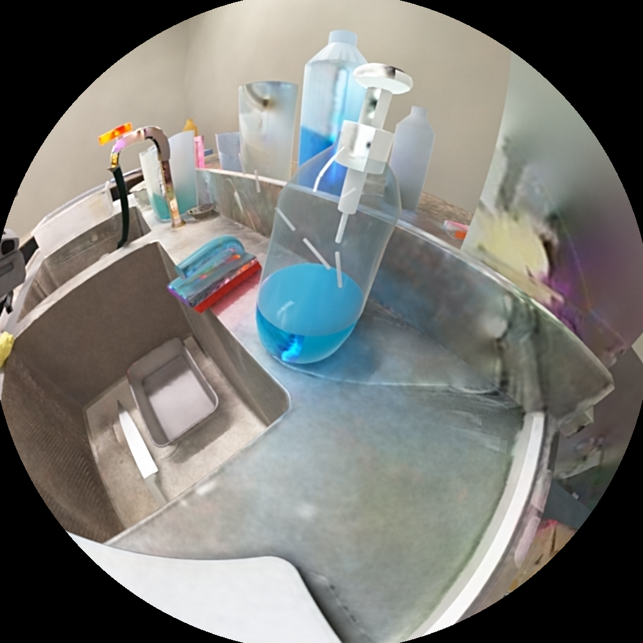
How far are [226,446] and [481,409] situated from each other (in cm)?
45.2

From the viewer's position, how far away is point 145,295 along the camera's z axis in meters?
0.417

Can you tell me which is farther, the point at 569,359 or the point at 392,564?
the point at 569,359

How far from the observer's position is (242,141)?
372 millimetres

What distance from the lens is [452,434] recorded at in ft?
0.551

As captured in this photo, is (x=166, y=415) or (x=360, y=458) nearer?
(x=360, y=458)

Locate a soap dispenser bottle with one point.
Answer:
[351,220]

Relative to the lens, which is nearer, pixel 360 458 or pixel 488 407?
pixel 360 458

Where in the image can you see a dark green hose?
(117, 176)

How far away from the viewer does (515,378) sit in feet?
0.593

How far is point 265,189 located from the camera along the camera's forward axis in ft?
1.033

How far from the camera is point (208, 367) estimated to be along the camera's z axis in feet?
1.704

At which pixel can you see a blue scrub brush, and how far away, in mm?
(194, 289), 228 mm

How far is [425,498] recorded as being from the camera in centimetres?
12.9

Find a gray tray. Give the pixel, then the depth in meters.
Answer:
[179,402], 0.441 meters

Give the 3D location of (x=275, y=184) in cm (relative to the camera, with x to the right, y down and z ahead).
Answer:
(-6.8, -20.3, 29.3)

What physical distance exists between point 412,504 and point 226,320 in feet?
0.833

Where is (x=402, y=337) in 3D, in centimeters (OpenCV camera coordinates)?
(9.0, 1.8, 24.4)

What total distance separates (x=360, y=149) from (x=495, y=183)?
199 mm

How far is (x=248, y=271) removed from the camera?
0.291 metres

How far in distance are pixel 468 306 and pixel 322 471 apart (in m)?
0.199
